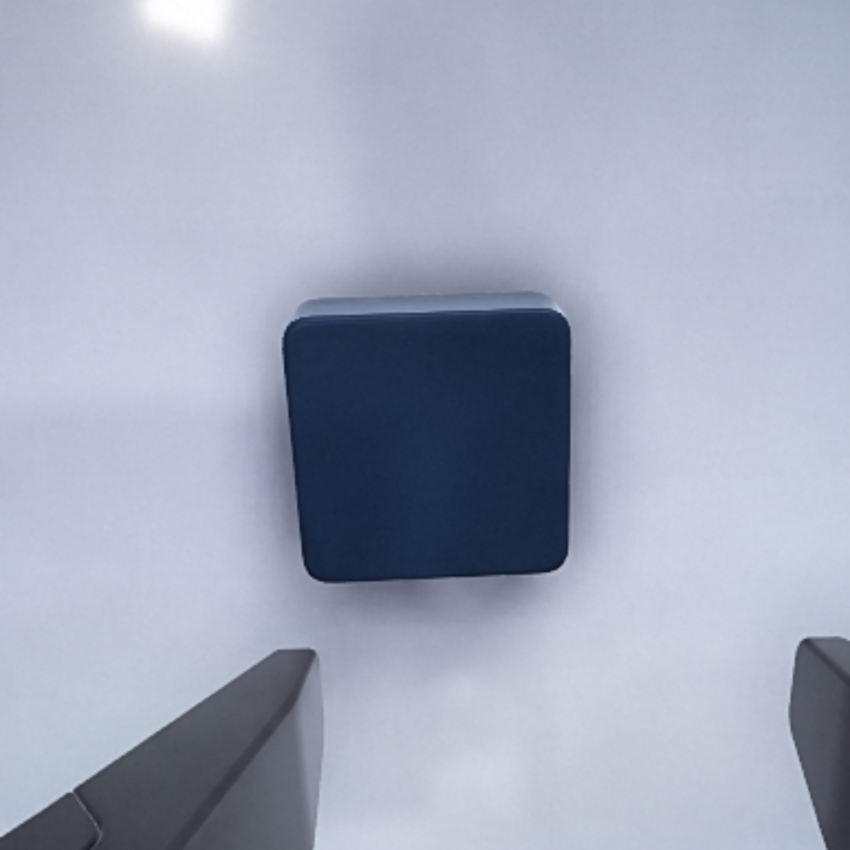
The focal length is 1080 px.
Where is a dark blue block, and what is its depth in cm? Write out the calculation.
Position in the image: (472, 404)
Edges: (425, 295), (435, 579)
Size in the image = sqrt((435 - 425)^2 + (579 - 295)^2) = 284 px
Physical size ≈ 3.3 cm
Depth = focal length * physical size / size in the image = 1080 * 3.3 / 284 = 12.5 cm
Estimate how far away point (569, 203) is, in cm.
12.4
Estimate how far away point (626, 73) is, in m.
0.119
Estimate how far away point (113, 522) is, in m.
0.137
